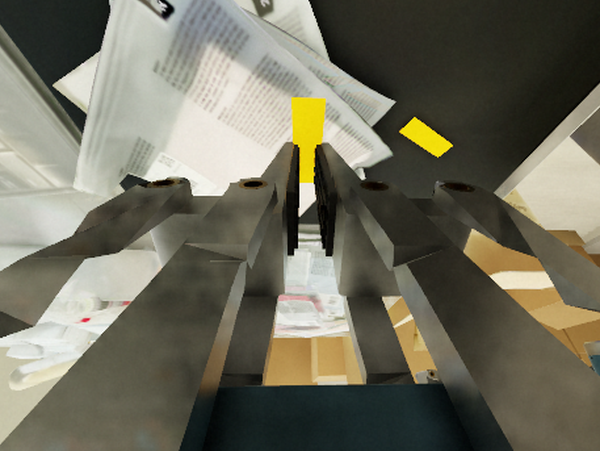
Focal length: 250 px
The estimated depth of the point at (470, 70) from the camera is 17 centimeters.
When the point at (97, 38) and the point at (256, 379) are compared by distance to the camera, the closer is the point at (256, 379).
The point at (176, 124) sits 17 centimeters from the camera.
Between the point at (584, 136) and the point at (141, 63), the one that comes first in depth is the point at (141, 63).
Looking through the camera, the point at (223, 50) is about 13 centimeters away.
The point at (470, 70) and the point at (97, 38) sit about 24 centimeters from each other.
